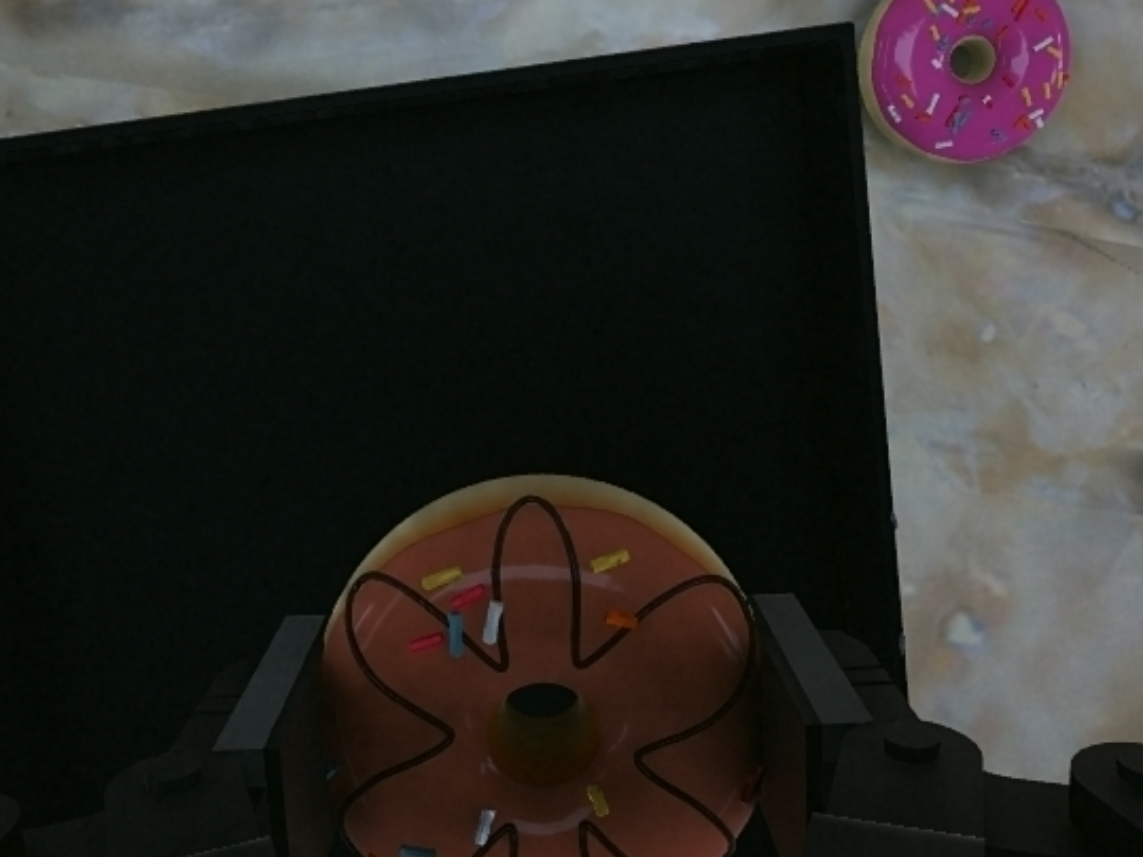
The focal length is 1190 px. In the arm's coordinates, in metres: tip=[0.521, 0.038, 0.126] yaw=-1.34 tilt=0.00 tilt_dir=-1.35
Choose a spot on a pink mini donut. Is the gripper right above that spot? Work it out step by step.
Pink mini donut: pixel (976, 115)
Where the gripper would land: (536, 532)
Gap right in the picture ≈ 0.124 m
Gap up in the picture ≈ 0.068 m
Picture right, in the arm's axes = (cos(yaw), sin(yaw)) = (cos(-1.34), sin(-1.34)) = (0.229, -0.973)
Picture up, in the arm's axes = (-sin(yaw), cos(yaw)) = (0.973, 0.229)
Move = gap right × picture right + gap up × picture up = 0.124 × (0.229, -0.973) + 0.068 × (0.973, 0.229) = (0.095, -0.105) m
Target = tip + move = (0.521, 0.038) + (0.095, -0.105) = (0.616, -0.067) m
Length of the move = √(0.095² + (-0.105)²) = 0.142 m
Lined up (within 0.02 m)? 0.142 ≥ 0.02, so no
